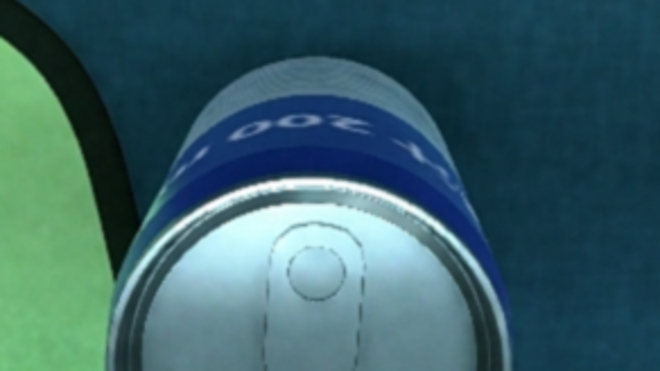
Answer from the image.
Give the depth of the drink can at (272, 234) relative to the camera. 17.4 cm
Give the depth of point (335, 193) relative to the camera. 17.3 cm
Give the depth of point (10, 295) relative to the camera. 27.8 cm
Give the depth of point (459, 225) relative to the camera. 17.8 cm
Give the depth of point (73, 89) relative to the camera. 26.8 cm
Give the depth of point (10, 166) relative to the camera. 27.2 cm
